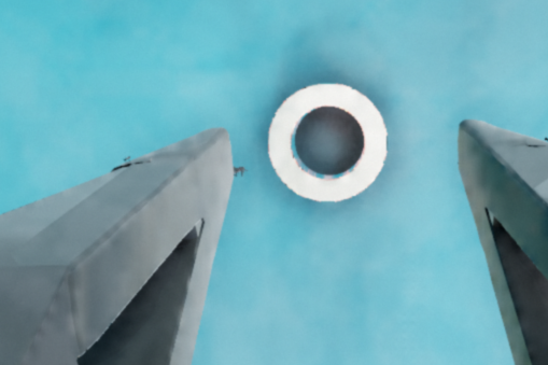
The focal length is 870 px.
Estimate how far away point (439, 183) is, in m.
0.192
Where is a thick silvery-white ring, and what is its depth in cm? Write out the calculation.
Position in the image: (293, 106)
Edges: (327, 82), (327, 202)
Apparent span = 202 - 82 = 120 px
Physical span ≈ 2.5 cm
Distance = focal length × physical span / apparent span = 870 × 2.5 / 120 = 18.1 cm
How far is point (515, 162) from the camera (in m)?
0.130
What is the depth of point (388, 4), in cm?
19.1
